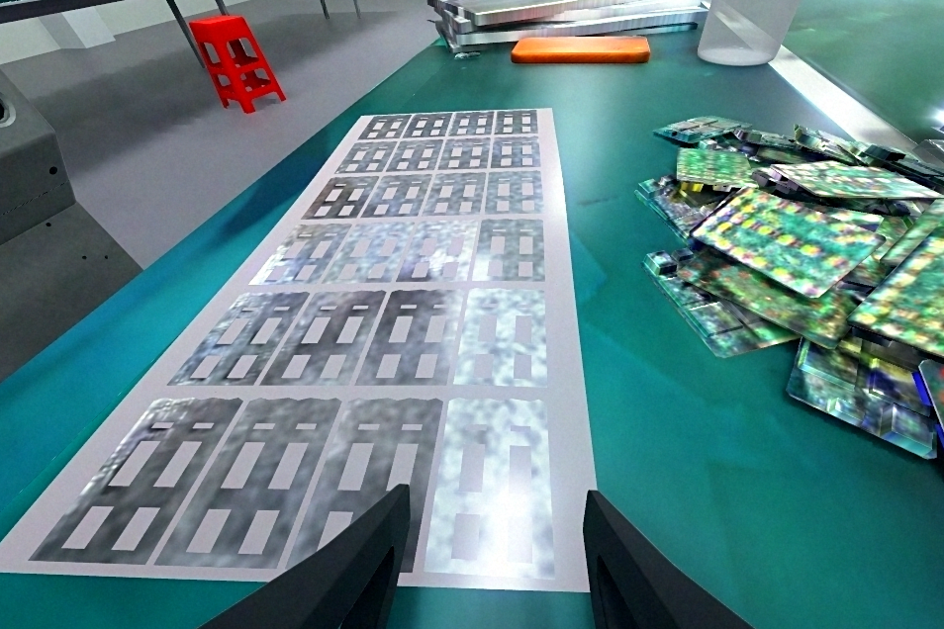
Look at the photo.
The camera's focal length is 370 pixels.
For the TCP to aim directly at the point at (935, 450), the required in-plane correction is 14.2 cm to the right and 0.3 cm up.
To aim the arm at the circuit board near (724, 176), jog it 12.8 cm to the right and 9.4 cm up.
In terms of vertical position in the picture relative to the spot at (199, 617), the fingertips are further up.
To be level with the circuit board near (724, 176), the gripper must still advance 15.4 cm.
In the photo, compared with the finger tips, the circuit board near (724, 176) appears higher.
